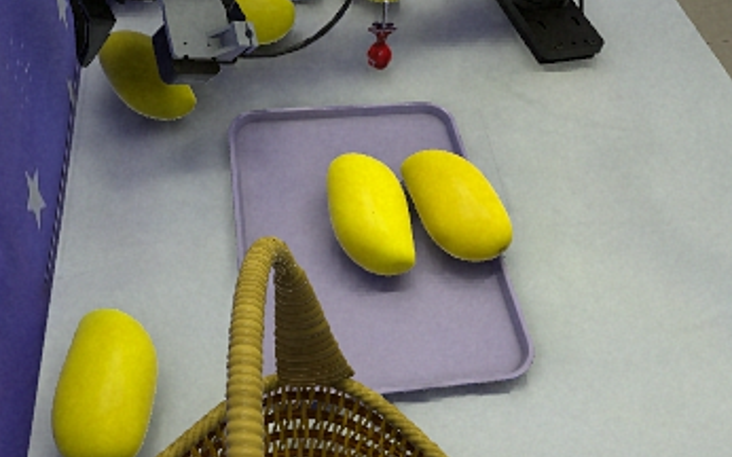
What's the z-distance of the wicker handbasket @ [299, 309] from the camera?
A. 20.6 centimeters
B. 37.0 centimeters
B.
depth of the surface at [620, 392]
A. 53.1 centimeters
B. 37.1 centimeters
A.
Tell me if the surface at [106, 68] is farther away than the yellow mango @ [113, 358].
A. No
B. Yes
B.
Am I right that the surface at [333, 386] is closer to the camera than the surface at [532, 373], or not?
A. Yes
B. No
A.
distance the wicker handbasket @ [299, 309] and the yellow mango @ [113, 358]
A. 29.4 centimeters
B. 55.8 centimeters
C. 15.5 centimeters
C.
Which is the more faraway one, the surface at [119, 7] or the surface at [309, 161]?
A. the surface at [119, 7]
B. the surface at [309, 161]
A.
